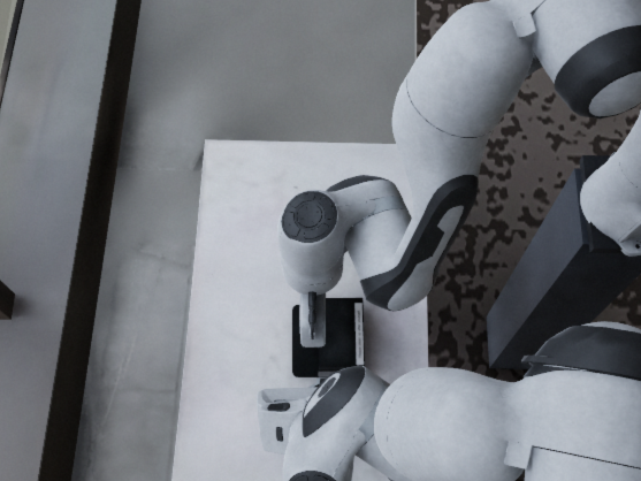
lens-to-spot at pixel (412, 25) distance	2.48m
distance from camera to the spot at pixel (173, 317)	2.11m
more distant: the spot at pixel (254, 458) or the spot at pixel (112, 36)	the spot at pixel (112, 36)
